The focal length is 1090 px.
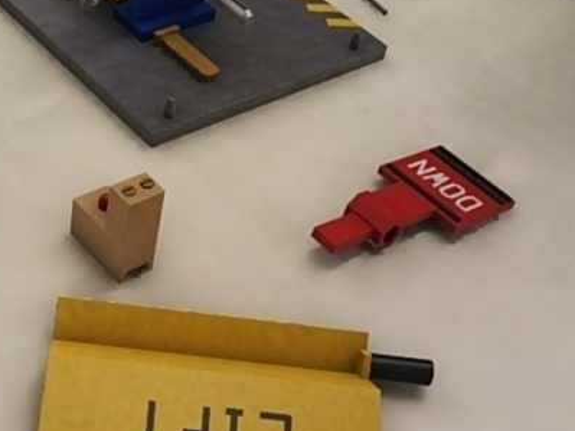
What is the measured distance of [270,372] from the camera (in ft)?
1.812

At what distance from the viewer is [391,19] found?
0.872m

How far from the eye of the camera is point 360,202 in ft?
2.181

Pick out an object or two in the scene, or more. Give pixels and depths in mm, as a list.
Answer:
- yellow angled plate [244,397]: 530 mm

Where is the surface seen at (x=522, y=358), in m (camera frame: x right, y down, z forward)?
(0.131, 0.081, 0.626)

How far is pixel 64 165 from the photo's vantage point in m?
0.669

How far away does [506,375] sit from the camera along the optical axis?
613 millimetres

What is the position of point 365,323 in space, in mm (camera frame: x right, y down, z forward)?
(43, 61, 620)

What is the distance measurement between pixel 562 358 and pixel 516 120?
22.4cm

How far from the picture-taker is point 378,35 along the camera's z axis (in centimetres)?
85.1

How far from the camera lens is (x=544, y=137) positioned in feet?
2.599

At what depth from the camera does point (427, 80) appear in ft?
2.685

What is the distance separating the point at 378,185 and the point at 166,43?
177 mm
